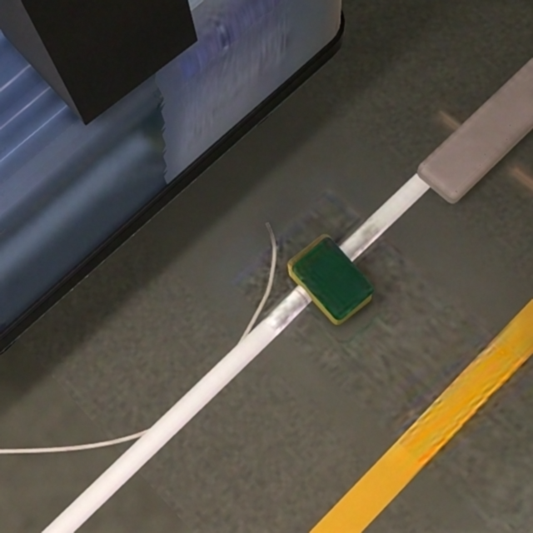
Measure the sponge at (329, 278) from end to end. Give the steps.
True size ≈ 10.7 cm
Edges: (303, 249), (357, 310)
Size in the image = √((357 − 303)² + (310 − 249)²) = 81 px
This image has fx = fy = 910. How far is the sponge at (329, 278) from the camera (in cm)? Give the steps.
Depth = focal length × true size / size in the image = 910 × 10.7 / 81 = 120.2 cm
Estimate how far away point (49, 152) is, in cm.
88.7
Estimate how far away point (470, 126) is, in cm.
123.7
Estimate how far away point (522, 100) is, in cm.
124.5
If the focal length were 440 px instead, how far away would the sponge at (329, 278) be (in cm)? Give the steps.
Depth = focal length × true size / size in the image = 440 × 10.7 / 81 = 58.1 cm
